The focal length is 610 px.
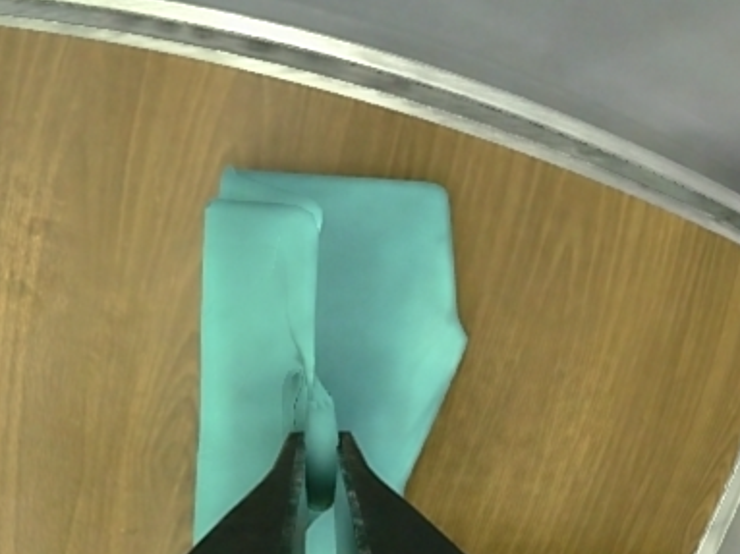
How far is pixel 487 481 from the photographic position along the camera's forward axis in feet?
0.964

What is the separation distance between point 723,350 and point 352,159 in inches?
9.34

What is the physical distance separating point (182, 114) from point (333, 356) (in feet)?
0.396

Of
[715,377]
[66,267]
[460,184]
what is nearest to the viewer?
[66,267]

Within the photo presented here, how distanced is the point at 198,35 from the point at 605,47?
0.595ft

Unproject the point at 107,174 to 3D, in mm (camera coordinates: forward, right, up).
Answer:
(239, -109, 45)

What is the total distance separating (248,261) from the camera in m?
0.181

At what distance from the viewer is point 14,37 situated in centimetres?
22.2

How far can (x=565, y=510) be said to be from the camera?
12.07 inches

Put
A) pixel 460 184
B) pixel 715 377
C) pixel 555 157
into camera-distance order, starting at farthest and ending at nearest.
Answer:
1. pixel 715 377
2. pixel 555 157
3. pixel 460 184

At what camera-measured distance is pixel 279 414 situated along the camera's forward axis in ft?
0.612

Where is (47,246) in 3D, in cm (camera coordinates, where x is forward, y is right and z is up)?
(23.7, -13.8, 1.5)

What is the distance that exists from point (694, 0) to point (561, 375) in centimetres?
18.5

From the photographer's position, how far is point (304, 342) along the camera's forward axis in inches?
6.84

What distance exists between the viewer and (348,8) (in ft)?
0.958

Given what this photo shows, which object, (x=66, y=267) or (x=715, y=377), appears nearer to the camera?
(x=66, y=267)

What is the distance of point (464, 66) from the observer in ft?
1.118

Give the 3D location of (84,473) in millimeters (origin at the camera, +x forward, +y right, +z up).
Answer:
(253, -133, -91)

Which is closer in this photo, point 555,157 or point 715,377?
point 555,157

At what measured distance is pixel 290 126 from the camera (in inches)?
9.92

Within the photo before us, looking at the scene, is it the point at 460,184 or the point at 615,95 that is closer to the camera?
the point at 460,184

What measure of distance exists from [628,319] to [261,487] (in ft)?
0.741

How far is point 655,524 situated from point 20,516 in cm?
35.6
